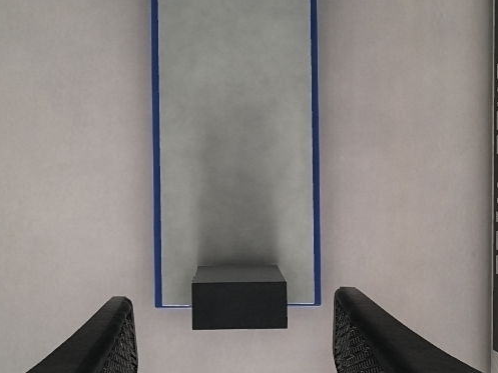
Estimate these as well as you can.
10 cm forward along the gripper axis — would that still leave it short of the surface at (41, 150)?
no
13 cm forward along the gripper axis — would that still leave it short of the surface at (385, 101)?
no
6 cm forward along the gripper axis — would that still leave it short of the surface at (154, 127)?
no
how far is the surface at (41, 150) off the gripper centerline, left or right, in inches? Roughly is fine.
left 3 in
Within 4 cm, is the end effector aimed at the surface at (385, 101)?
no
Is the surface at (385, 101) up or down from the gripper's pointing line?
up
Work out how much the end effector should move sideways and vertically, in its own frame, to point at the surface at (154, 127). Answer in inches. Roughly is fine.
left 1 in, then up 2 in
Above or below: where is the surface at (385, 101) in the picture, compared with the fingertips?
above
